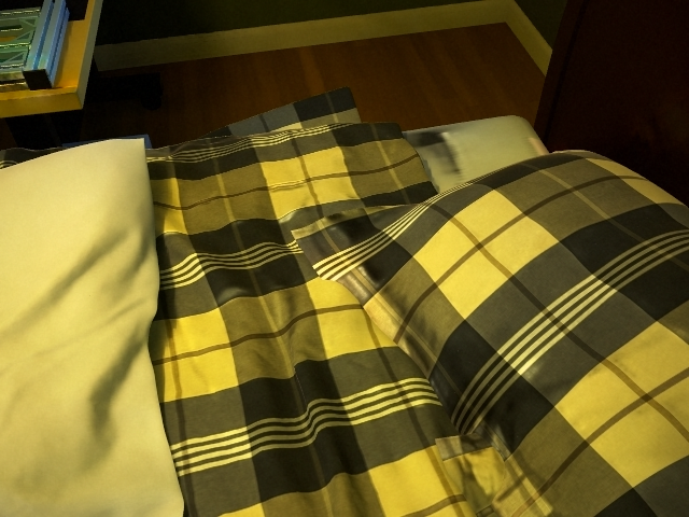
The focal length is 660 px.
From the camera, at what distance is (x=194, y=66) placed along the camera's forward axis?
2.564m

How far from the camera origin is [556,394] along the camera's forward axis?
0.736 metres

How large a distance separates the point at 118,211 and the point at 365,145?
18.29 inches

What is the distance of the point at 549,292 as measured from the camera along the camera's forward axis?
2.619 ft

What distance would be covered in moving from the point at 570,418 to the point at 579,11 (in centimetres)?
94.4

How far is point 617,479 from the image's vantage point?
0.606m

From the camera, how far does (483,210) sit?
916 mm

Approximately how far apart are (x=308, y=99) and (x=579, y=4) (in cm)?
58.4

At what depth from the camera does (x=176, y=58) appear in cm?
257.8

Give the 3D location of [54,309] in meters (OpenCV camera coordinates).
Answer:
(-0.368, 0.065, 0.843)

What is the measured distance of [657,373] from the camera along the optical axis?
0.679 meters

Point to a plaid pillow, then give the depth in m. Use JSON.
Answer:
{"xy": [464, 462], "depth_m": 0.757}

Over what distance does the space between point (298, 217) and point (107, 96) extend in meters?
1.485

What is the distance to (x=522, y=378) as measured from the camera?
768 mm

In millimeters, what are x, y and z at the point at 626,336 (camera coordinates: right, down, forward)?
(310, 86, 732)

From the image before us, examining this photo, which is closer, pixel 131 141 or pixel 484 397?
pixel 484 397

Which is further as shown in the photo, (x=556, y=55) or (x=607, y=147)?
(x=556, y=55)

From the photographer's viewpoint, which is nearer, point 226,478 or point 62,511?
point 62,511
